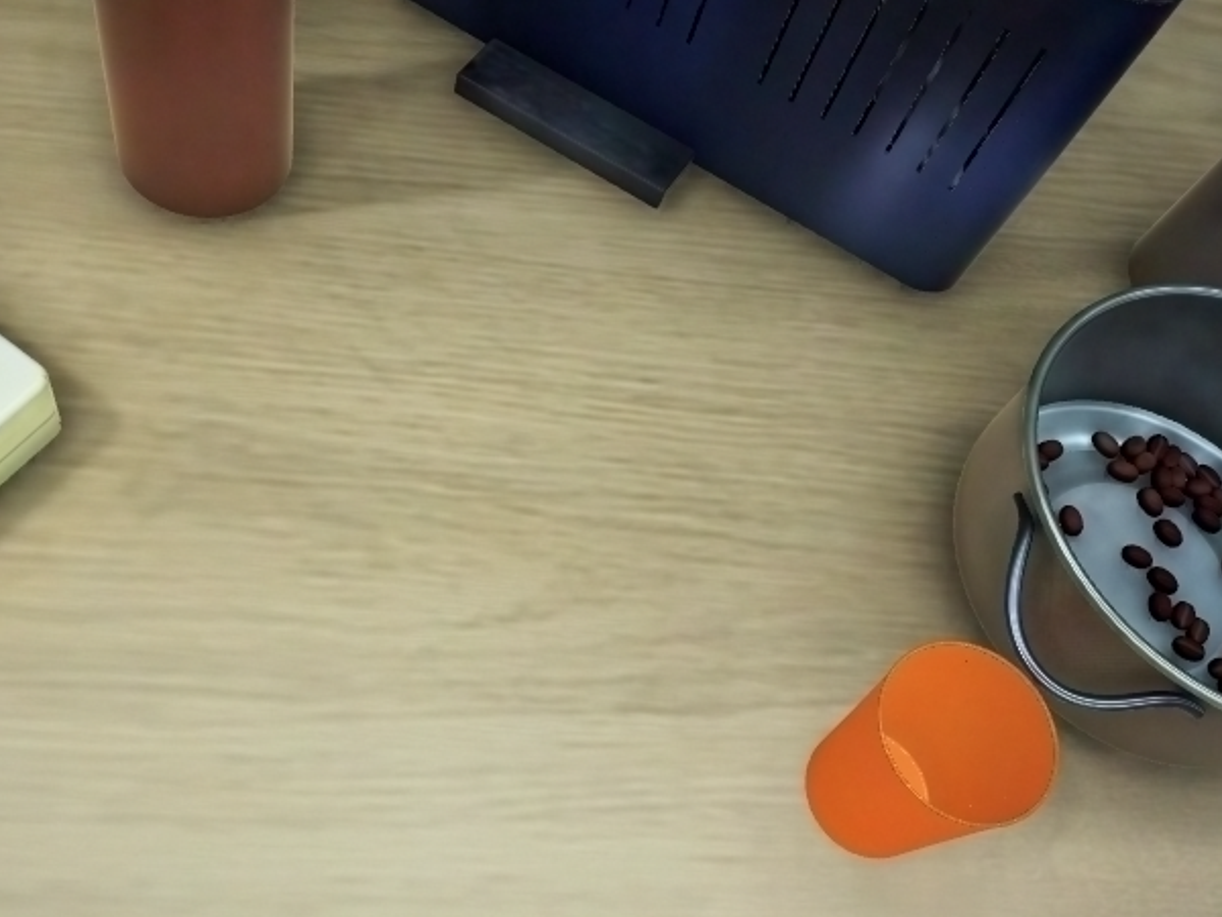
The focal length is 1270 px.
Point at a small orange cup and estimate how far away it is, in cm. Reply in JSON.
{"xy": [954, 708], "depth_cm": 29.6}
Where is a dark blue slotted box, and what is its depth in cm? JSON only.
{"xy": [817, 125], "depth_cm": 35.9}
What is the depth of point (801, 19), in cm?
33.7
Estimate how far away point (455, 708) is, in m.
0.304
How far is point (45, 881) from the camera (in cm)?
27.1
